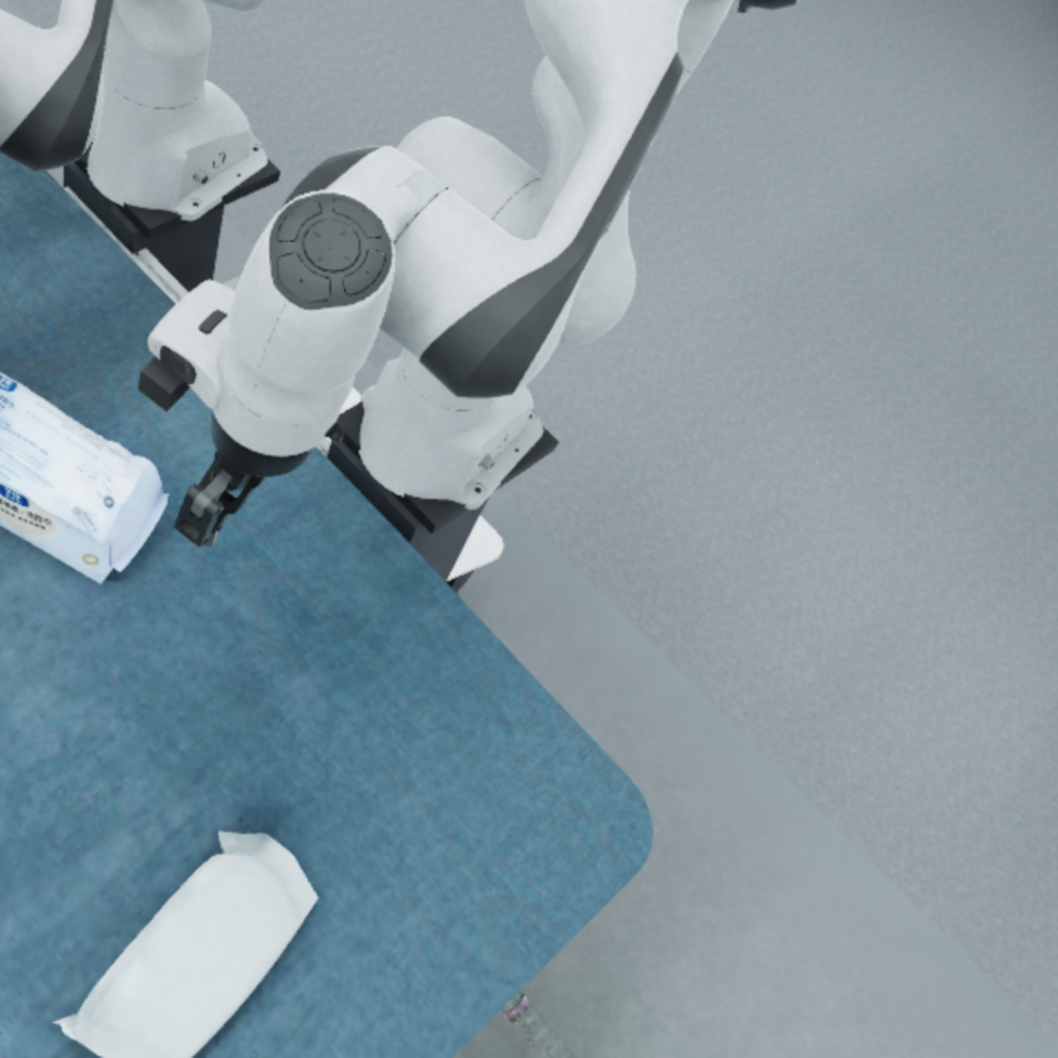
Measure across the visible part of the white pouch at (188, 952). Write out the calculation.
True size: about 10.1 cm
Endpoints: (151, 920), (243, 1001)
Size in the image = sqrt((243 - 151)^2 + (1001 - 920)^2) = 123 px
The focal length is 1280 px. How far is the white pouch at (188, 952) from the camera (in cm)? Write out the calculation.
Distance = focal length * true size / size in the image = 1280 * 10.1 / 123 = 105.1 cm
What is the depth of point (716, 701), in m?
2.242
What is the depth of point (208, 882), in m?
1.086
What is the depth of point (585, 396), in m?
2.560
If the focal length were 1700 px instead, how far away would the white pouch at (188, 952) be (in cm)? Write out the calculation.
Distance = focal length * true size / size in the image = 1700 * 10.1 / 123 = 139.6 cm
